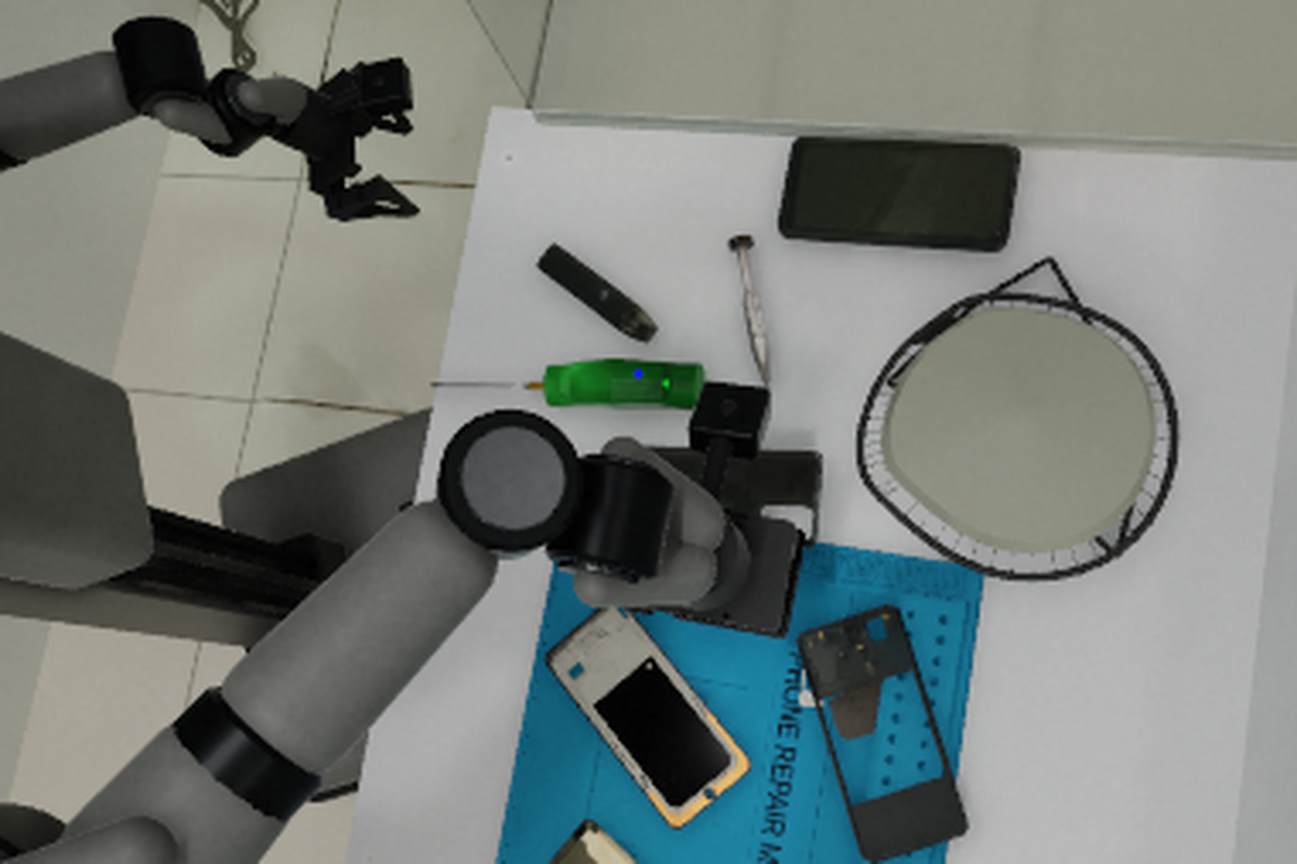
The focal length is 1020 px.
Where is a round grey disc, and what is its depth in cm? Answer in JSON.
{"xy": [1035, 428], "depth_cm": 57.9}
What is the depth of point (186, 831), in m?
0.403
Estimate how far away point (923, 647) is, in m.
0.679
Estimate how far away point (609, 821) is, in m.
0.712
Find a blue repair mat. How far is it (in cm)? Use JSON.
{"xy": [790, 845], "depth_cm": 68.2}
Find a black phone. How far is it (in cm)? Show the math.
Pixel: (841, 199)
Edge pixels: (785, 186), (1012, 199)
Apparent size = sqrt((1012 - 785)^2 + (199 - 186)^2) = 227 px
Actual size ≈ 16.0 cm
Distance from the camera = focal length * actual size / apparent size = 1020 * 16.0 / 227 = 71.9 cm
